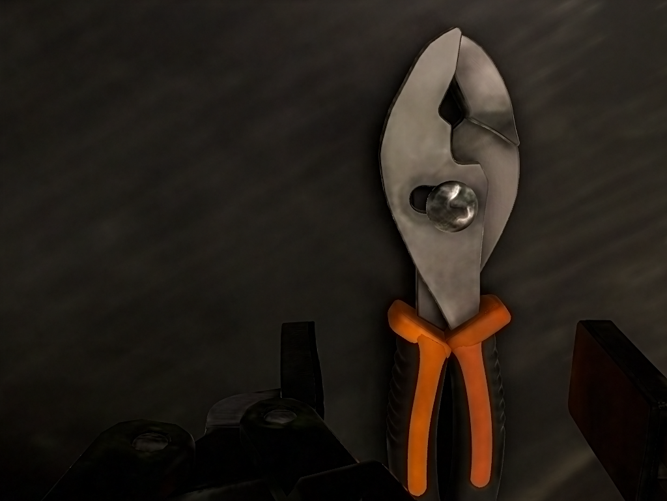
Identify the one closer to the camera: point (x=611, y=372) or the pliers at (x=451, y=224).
point (x=611, y=372)

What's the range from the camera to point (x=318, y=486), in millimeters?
roughly 93 mm

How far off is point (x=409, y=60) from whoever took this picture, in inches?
roughly 7.8 in

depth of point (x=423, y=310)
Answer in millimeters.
roughly 208 mm

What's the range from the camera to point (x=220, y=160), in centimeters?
roughly 20.4 cm

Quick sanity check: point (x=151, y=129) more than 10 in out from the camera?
no

